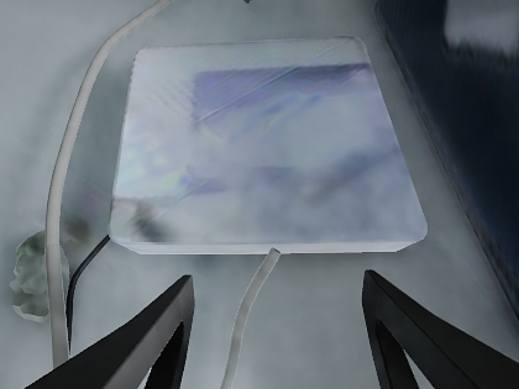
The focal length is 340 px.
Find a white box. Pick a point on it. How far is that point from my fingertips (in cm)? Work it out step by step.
Where the fingertips would meet: pixel (277, 287), depth ~ 11.8 cm
White box: pixel (205, 150), depth ~ 16.6 cm
Forward = object depth - fingertip depth = 16.6 - 11.8 = 4.8 cm
Right of the fingertips ~ -3.4 cm
Down from the fingertips ~ -4.8 cm
Straight-line distance = sqrt(forward**2 + right**2 + down**2) = sqrt(4.8**2 + (-3.4)**2 + (-4.8)**2) = 7.6 cm
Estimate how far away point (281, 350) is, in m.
0.16
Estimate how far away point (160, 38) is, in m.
0.25
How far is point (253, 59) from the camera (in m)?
0.19
